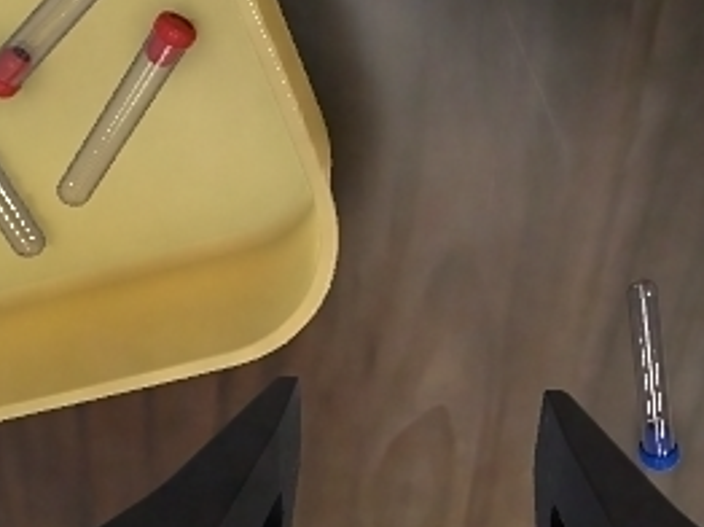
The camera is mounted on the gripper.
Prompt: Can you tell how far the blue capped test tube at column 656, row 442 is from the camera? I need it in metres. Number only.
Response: 0.328

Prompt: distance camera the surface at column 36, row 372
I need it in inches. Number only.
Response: 11.7

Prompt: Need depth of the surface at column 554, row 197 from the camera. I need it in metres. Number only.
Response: 0.296

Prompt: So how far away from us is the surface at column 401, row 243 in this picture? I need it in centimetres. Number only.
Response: 31.4

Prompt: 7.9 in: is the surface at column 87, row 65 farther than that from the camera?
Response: yes

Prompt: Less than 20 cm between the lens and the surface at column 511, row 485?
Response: no

